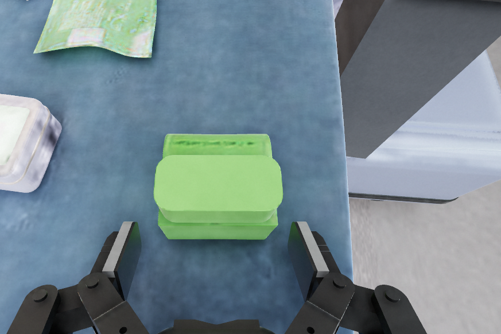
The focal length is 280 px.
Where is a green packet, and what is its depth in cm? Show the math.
Location: (129, 17)
Opposite edges: (47, 17), (155, 21)
Size in the image = √((155 - 47)² + (21 - 17)²) = 108 px
True size ≈ 9.7 cm
Distance = focal length · true size / size in the image = 280 · 9.7 / 108 = 25.1 cm
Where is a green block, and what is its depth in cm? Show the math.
Location: (211, 194)
Opposite edges: (153, 186), (282, 186)
Size in the image = 282 - 153 = 129 px
True size ≈ 6.1 cm
Distance = focal length · true size / size in the image = 280 · 6.1 / 129 = 13.2 cm
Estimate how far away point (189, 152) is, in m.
0.161
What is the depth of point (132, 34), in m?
0.238
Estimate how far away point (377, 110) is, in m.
0.442
